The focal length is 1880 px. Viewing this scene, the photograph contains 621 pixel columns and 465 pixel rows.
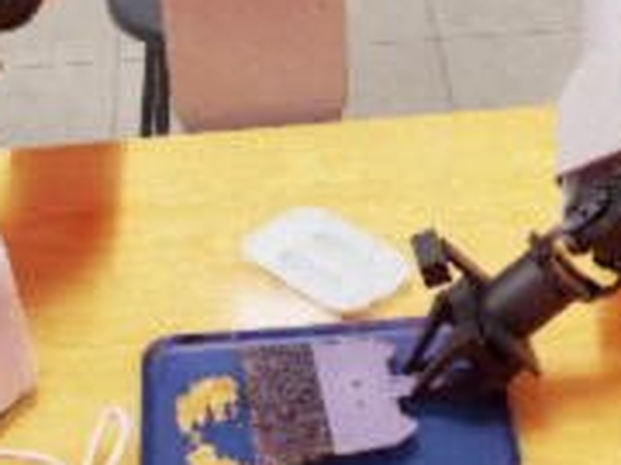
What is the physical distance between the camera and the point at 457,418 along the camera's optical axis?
1.560 metres

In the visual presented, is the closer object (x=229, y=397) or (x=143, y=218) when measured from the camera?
(x=229, y=397)

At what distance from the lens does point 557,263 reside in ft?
4.925

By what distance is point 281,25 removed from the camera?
188.5 centimetres

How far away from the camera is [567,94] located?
1568mm

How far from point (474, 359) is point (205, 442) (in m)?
0.231

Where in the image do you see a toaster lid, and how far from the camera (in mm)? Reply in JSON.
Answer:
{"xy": [329, 256], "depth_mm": 1733}

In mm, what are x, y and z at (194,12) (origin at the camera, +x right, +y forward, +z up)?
(-116, 1869, 221)

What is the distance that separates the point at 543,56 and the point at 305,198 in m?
1.697

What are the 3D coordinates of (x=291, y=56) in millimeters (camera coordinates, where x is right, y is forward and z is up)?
(-19, 1908, 179)

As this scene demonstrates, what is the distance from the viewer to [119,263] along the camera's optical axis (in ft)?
5.759

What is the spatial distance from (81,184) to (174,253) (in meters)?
0.155

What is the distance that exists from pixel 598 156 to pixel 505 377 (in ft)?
0.639

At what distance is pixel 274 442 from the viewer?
151.9 centimetres

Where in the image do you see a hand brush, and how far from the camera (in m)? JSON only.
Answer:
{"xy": [284, 425], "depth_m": 1.532}

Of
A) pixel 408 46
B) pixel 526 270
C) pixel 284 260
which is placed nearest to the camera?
pixel 526 270

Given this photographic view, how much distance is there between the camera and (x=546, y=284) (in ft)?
4.894

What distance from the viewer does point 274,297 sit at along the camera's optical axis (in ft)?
5.590

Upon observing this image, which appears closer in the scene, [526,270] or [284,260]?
[526,270]
